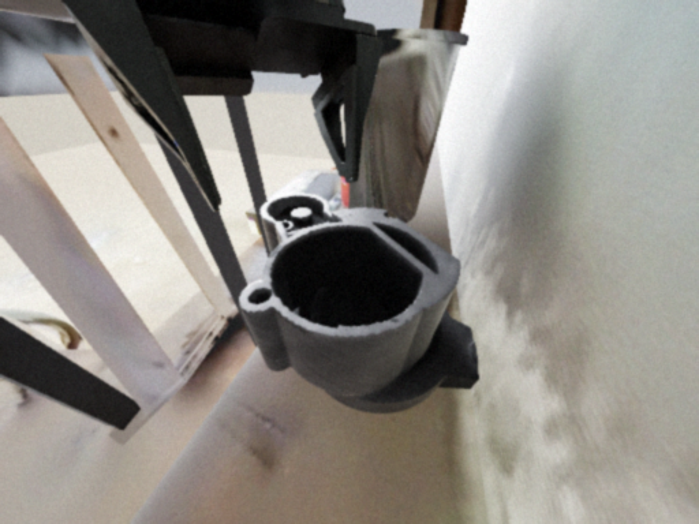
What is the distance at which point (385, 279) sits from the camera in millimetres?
136

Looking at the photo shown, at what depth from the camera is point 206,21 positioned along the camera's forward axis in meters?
0.120

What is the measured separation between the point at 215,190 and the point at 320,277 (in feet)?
0.260

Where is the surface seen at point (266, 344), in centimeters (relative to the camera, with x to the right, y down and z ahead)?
(-3.7, 3.7, 10.0)

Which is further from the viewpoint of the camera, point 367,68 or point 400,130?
point 400,130

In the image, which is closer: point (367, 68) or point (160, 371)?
point (367, 68)

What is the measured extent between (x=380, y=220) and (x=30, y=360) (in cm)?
65.6

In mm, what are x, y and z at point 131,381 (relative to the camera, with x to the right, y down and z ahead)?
(-516, 283, 533)

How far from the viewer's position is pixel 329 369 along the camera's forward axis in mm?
95

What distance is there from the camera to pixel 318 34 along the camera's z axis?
0.123 m

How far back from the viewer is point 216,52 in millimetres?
123

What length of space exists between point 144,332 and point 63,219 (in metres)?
0.285

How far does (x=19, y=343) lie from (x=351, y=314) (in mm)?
607

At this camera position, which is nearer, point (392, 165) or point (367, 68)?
point (367, 68)

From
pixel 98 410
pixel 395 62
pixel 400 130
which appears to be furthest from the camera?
pixel 98 410

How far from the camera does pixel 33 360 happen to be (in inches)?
15.51

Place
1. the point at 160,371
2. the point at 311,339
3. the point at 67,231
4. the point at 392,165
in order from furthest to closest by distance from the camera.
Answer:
the point at 160,371 > the point at 67,231 > the point at 392,165 > the point at 311,339

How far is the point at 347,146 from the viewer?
0.158 m

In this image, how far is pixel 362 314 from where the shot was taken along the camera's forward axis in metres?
0.144

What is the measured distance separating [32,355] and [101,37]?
61.0 centimetres

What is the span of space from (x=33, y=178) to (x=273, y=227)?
45.8 centimetres

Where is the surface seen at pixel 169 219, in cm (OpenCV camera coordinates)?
(-43.8, -10.5, 54.8)

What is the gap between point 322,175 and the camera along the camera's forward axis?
66.42 inches
